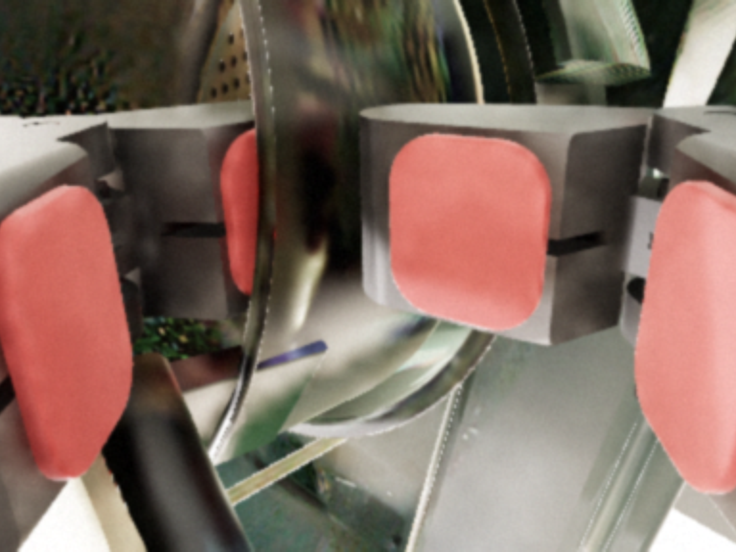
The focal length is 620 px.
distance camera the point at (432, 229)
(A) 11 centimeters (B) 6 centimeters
(A) 11 centimeters
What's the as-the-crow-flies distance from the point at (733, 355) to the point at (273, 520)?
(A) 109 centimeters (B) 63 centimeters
(B) 63 centimeters
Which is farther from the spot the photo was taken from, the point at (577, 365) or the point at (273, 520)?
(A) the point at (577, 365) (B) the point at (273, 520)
(B) the point at (273, 520)
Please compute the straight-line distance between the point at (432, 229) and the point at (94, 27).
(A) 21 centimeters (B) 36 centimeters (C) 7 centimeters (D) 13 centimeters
(A) 21 centimeters
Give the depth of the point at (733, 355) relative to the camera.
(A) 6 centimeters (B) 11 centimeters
(A) 6 centimeters
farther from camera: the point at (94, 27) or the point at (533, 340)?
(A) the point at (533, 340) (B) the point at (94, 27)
(B) the point at (94, 27)
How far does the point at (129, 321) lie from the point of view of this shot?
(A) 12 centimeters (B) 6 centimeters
(A) 12 centimeters
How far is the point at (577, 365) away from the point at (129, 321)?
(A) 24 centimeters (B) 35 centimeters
(A) 24 centimeters
